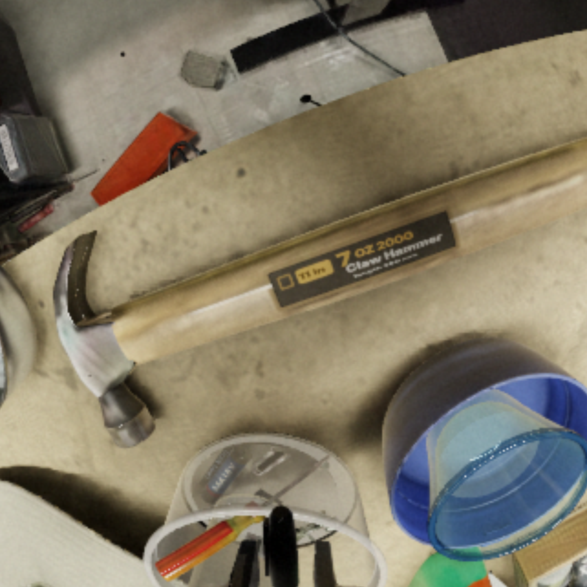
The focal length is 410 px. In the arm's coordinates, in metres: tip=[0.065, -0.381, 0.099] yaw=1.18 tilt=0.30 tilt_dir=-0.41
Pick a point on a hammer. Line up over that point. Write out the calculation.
Hammer: pixel (445, 231)
Going straight down, the gripper lands at: (286, 547)
Gap right in the image ≈ 0.060 m
Gap up in the image ≈ 0.122 m
Image right, in the arm's axes = (cos(yaw), sin(yaw)) = (cos(1.18), sin(1.18)) = (0.381, 0.925)
Image up, in the arm's axes = (-sin(yaw), cos(yaw)) = (-0.925, 0.381)
Move = gap right × image right + gap up × image up = 0.060 × (0.381, 0.925) + 0.122 × (-0.925, 0.381) = (-0.090, 0.102) m
Target = tip + move = (0.065, -0.381) + (-0.090, 0.102) = (-0.025, -0.279) m
Length of the move = √((-0.090)² + 0.102²) = 0.136 m
Lined up before moving (within 0.02 m)? 0.136 ≥ 0.02, so no
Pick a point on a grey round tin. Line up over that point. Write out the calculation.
Grey round tin: pixel (13, 352)
Going straight down, the gripper lands at: (286, 547)
Gap right in the image ≈ -0.134 m
Gap up in the image ≈ 0.066 m
Image right, in the arm's axes = (cos(yaw), sin(yaw)) = (cos(1.18), sin(1.18)) = (0.381, 0.925)
Image up, in the arm's axes = (-sin(yaw), cos(yaw)) = (-0.925, 0.381)
Move = gap right × image right + gap up × image up = -0.134 × (0.381, 0.925) + 0.066 × (-0.925, 0.381) = (-0.112, -0.099) m
Target = tip + move = (0.065, -0.381) + (-0.112, -0.099) = (-0.047, -0.480) m
Length of the move = √((-0.112)² + (-0.099)²) = 0.149 m
Lined up before moving (within 0.02 m)? 0.149 ≥ 0.02, so no
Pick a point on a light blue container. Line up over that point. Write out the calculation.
Light blue container: pixel (496, 487)
Going straight down, the gripper lands at: (286, 547)
Gap right in the image ≈ 0.109 m
Gap up in the image ≈ -0.010 m (as if seen from straight overhead; perspective puts the point's pixel above the landing spot)
Image right, in the arm's axes = (cos(yaw), sin(yaw)) = (cos(1.18), sin(1.18)) = (0.381, 0.925)
Image up, in the arm's axes = (-sin(yaw), cos(yaw)) = (-0.925, 0.381)
Move = gap right × image right + gap up × image up = 0.109 × (0.381, 0.925) + (-0.010) × (-0.925, 0.381) = (0.051, 0.097) m
Target = tip + move = (0.065, -0.381) + (0.051, 0.097) = (0.116, -0.284) m
Length of the move = √(0.051² + 0.097²) = 0.110 m
Lined up before moving (within 0.02 m)? 0.110 ≥ 0.02, so no
